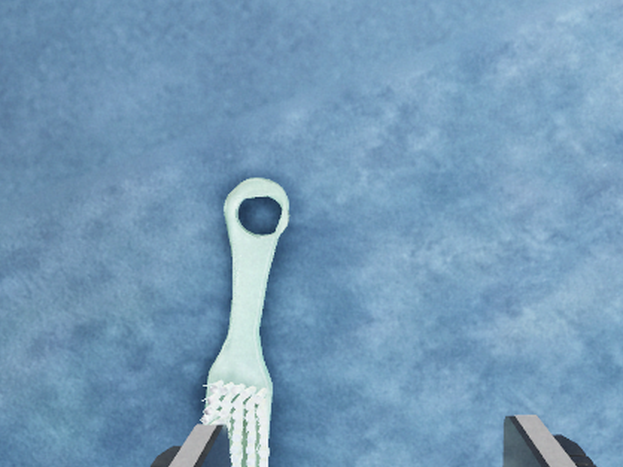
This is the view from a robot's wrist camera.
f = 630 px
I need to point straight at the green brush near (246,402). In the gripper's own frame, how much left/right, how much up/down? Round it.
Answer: 5 cm left / 4 cm down
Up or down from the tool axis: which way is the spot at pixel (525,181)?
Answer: up
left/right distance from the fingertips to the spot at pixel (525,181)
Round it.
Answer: 8 cm right
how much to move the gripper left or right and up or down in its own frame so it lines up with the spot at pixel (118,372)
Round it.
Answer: 12 cm left / 3 cm down
